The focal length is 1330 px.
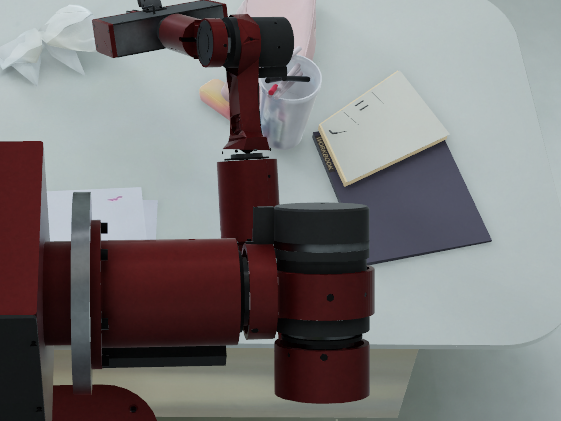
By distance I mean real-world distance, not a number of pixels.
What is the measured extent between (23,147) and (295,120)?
0.801 m

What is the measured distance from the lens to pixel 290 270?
114.6 cm

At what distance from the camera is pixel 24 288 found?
1028mm

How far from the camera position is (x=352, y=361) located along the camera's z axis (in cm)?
114.8

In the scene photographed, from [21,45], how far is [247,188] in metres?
0.619

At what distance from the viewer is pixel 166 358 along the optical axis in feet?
3.836

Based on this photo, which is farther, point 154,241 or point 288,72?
point 288,72

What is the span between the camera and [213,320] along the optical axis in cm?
112.3

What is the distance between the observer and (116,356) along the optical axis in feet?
3.817

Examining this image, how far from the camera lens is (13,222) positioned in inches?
42.01

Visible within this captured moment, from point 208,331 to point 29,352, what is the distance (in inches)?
6.28

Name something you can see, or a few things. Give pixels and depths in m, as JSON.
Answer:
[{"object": "cream book", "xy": [406, 121], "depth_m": 1.971}, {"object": "dark book", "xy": [400, 225], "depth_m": 1.865}, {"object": "crumpled white tissue", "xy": [54, 35], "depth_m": 1.983}]

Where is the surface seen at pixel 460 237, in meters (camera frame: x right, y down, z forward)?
(0.250, 0.037, 1.864)

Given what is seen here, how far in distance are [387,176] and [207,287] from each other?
83.6 centimetres

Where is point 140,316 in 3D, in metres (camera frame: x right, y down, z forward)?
(-0.117, 0.089, 1.113)

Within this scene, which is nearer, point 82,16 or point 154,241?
point 154,241

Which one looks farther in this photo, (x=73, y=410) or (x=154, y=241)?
(x=73, y=410)

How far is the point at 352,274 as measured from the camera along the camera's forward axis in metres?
1.136
